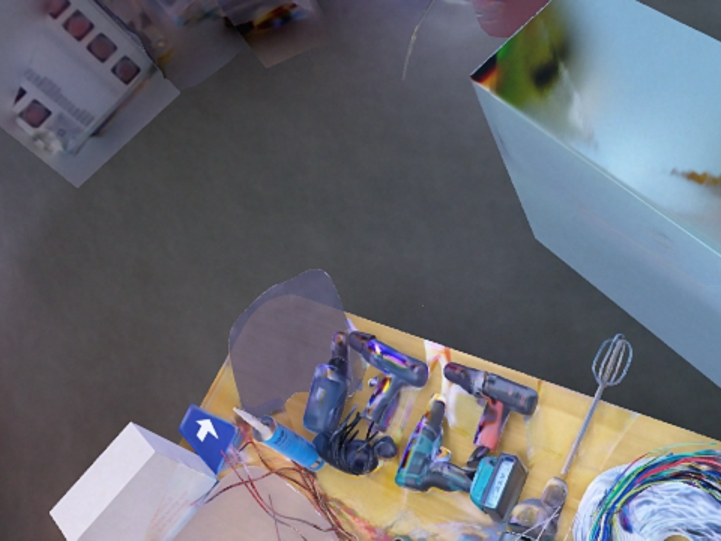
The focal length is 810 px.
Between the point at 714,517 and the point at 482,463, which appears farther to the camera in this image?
the point at 482,463

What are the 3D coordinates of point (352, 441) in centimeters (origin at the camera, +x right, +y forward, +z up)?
(-1.5, 151.6, -32.1)

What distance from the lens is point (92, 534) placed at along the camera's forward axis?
147.1 centimetres

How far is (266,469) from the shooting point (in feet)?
5.35

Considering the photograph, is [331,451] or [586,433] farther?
[331,451]

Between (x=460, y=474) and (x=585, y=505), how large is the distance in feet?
0.74

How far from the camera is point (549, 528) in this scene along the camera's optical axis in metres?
1.31

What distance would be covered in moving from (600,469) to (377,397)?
429mm

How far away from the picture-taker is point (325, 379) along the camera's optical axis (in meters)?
1.59

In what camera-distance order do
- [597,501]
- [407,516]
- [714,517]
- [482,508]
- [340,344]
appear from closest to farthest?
[714,517], [597,501], [482,508], [407,516], [340,344]

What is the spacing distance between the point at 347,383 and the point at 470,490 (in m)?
0.35

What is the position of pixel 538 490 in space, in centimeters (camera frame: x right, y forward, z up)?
(31.1, 140.1, -38.5)

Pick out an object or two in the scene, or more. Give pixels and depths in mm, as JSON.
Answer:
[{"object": "white carton", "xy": [140, 477], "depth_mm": 1481}, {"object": "teal cordless drill", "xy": [491, 474], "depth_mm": 1371}]

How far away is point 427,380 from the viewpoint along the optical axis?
5.191 feet

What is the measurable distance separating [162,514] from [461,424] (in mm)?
607

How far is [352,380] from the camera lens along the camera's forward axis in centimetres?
162.9

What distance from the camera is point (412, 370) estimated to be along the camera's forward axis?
5.078 ft

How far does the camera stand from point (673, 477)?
3.921ft
